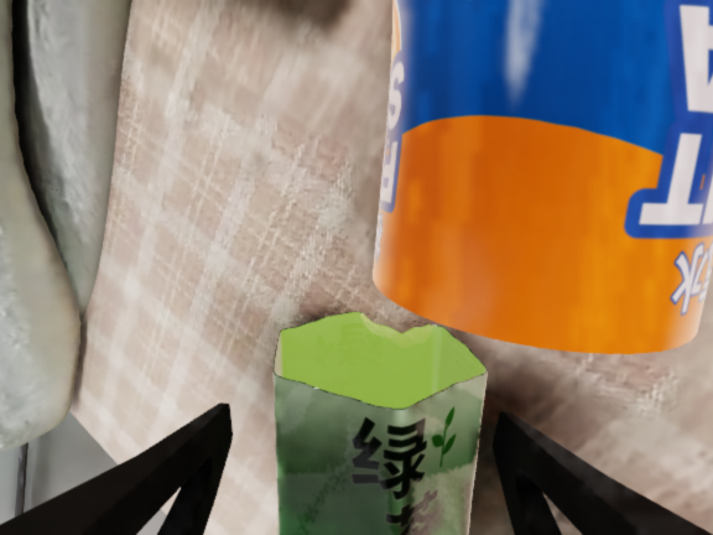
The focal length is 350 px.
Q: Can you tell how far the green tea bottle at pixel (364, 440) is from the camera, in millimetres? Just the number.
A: 79
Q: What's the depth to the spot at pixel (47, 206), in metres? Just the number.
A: 0.154
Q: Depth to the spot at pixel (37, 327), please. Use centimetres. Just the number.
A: 16.8
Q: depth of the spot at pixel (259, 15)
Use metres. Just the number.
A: 0.123
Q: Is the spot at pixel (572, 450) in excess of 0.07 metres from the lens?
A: Yes.
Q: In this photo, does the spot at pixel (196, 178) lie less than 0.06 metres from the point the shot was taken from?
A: No.
